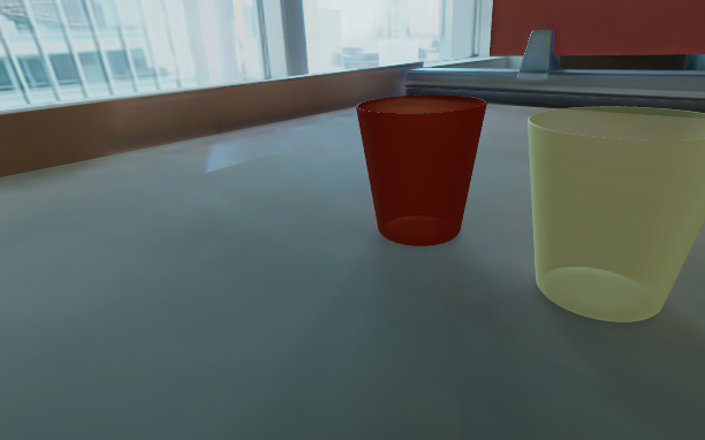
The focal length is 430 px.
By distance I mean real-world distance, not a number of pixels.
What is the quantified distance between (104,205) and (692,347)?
399mm

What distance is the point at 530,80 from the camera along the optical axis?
0.735 m

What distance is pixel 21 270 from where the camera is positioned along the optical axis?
26.2cm

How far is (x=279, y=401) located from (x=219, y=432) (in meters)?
0.022

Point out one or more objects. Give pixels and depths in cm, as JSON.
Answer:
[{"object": "red cup", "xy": [415, 133], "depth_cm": 22.9}, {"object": "pale yellow cup", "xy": [647, 187], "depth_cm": 15.8}]

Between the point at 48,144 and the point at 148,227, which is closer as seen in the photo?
the point at 148,227

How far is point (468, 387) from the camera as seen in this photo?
0.529 ft

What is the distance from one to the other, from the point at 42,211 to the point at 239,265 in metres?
0.222

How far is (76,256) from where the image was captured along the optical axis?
0.277 metres

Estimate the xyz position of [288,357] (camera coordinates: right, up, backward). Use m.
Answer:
(-0.026, -0.057, -0.180)

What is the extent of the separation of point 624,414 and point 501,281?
0.284 feet

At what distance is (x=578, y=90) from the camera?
0.682 metres

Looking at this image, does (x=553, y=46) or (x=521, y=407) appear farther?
(x=553, y=46)

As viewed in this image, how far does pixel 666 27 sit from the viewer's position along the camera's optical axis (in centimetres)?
61.0

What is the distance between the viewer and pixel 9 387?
0.170m

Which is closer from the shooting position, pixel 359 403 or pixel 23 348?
pixel 359 403

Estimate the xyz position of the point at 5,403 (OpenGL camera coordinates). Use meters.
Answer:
(-0.131, -0.069, -0.163)

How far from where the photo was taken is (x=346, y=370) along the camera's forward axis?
0.564 feet
